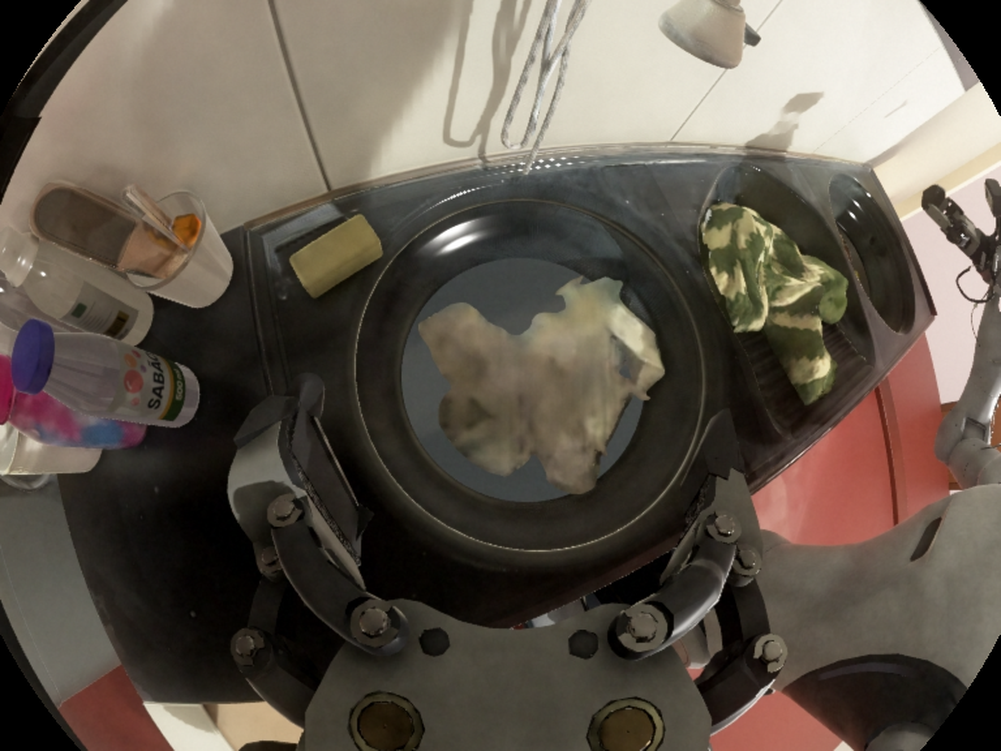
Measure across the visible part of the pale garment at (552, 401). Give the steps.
True span: about 24.4 cm
Opposite edges: (534, 317), (573, 493)
Span in the image = sqrt((573 - 534)^2 + (493 - 317)^2) = 180 px
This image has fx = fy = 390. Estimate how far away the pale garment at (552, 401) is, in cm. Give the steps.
Distance = focal length * true span / span in the image = 390 * 24.4 / 180 = 52.9 cm
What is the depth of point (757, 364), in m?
0.524
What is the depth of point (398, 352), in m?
0.478
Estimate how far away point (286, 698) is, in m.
0.048
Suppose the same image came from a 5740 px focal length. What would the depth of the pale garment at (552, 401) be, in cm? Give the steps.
Distance = focal length * true span / span in the image = 5740 * 24.4 / 180 = 778.1 cm
